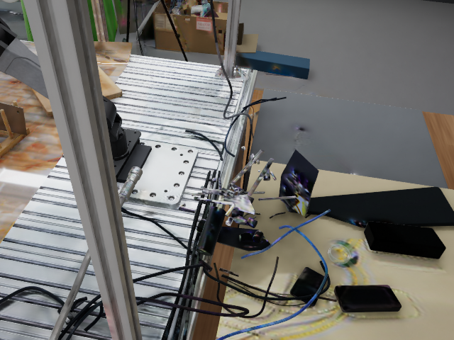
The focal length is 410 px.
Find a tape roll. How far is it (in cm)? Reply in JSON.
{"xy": [334, 258], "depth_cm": 88.3}
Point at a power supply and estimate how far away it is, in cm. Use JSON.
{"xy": [348, 302], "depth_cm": 79.7}
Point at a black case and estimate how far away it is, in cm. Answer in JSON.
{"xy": [416, 243], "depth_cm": 89.1}
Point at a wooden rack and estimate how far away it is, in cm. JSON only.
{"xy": [15, 137], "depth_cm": 108.8}
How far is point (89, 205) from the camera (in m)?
0.39
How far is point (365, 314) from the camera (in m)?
0.80
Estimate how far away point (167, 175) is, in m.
1.01
